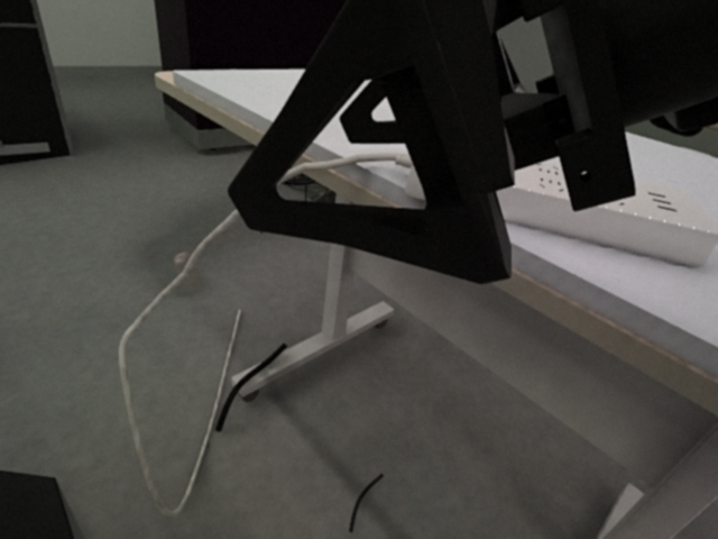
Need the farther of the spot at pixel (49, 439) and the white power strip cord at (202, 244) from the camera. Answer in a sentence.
Checking the spot at pixel (49, 439) against the white power strip cord at (202, 244), the farther from the camera turns out to be the spot at pixel (49, 439).
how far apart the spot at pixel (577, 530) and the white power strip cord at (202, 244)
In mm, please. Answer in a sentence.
In the real scene, the spot at pixel (577, 530) and the white power strip cord at (202, 244) are separated by 920mm, point to point.
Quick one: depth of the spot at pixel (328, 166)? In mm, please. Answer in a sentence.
Seen from the camera, the spot at pixel (328, 166) lies at a depth of 369mm.
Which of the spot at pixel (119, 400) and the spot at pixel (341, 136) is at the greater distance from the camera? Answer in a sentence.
Checking the spot at pixel (119, 400) against the spot at pixel (341, 136), the farther from the camera turns out to be the spot at pixel (119, 400).
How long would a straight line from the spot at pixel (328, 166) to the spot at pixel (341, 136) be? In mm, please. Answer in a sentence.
The distance of the spot at pixel (328, 166) from the spot at pixel (341, 136) is about 88mm.
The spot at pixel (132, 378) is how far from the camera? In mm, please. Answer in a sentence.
The distance between the lens and the spot at pixel (132, 378) is 1022mm.
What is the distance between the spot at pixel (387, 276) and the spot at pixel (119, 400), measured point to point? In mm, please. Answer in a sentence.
The actual distance between the spot at pixel (387, 276) and the spot at pixel (119, 400) is close to 677mm.
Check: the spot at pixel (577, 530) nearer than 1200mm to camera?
Yes
